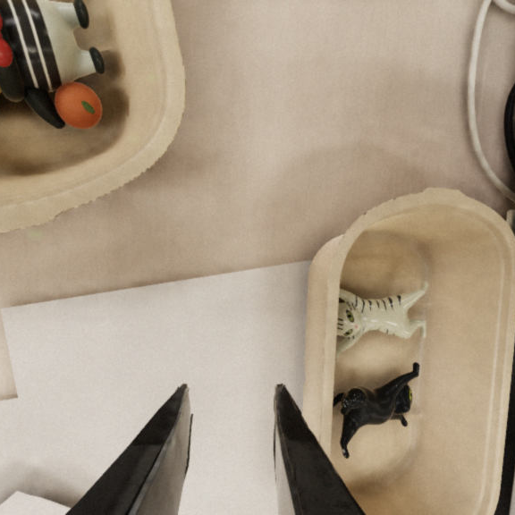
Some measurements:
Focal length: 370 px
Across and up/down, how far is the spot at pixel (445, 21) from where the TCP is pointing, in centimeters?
Right by 11.9 centimetres and up by 11.0 centimetres.
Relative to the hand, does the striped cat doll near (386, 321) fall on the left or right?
Right.
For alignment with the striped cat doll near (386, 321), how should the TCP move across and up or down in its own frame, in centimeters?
Right by 7.2 centimetres and down by 3.3 centimetres.
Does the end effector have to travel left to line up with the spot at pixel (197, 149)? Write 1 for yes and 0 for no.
1
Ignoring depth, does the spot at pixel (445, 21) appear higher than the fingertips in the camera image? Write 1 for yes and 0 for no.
1.
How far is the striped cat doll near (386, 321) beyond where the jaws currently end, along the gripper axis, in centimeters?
7.7 centimetres.
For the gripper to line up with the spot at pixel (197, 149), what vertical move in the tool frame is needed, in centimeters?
Up by 5.2 centimetres.
